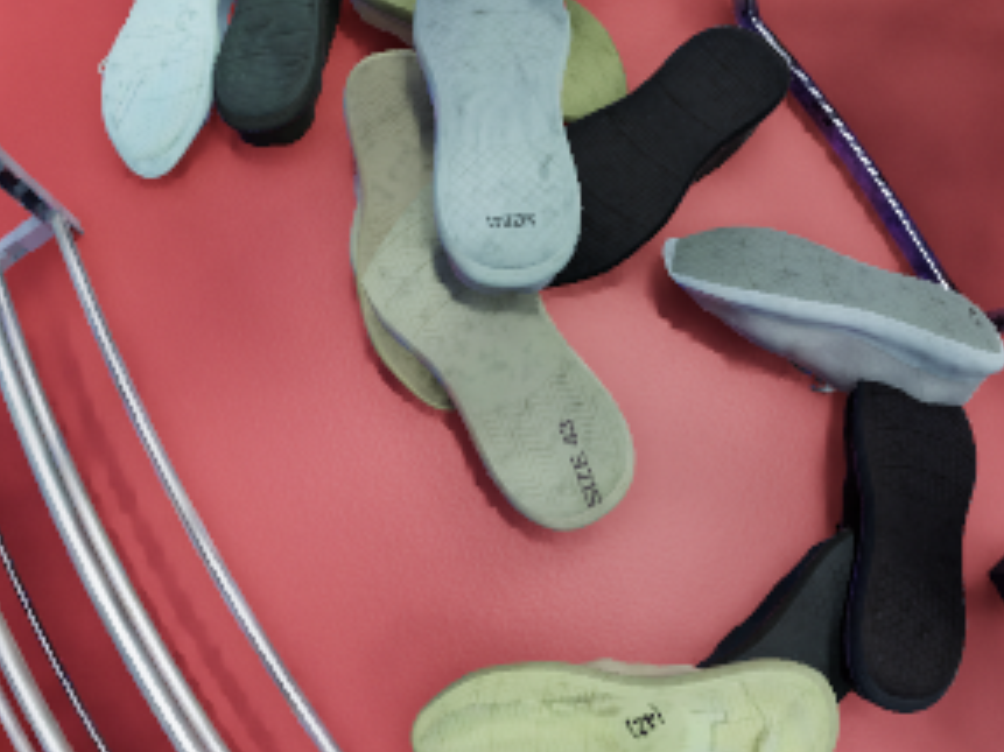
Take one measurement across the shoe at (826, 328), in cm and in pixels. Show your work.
True span ≈ 8.9 cm
Endpoints: (810, 377), (850, 259)
Span in the image = √((850 − 810)² + (377 − 259)²) = 125 px
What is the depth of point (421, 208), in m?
0.497
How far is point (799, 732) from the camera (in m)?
0.408
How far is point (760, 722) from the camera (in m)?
0.407
